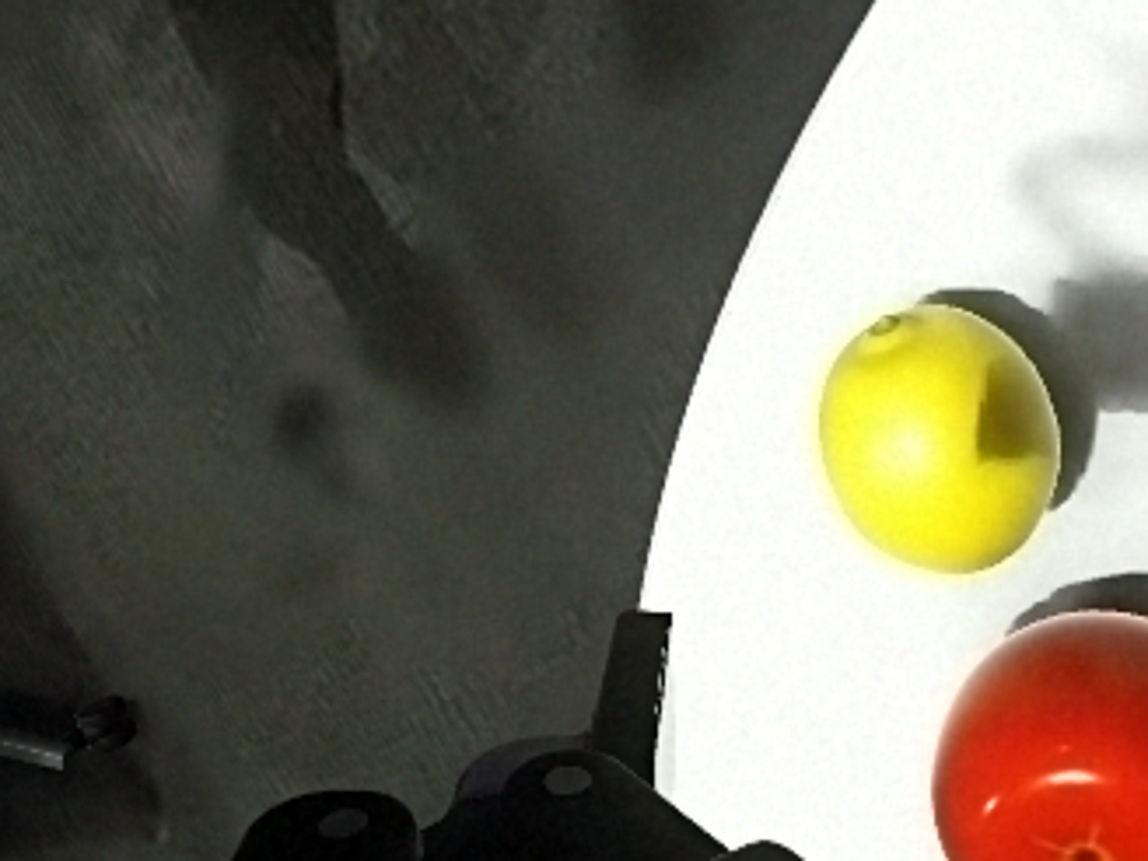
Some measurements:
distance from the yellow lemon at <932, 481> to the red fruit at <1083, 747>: 2.5 inches
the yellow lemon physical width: 2.0 inches
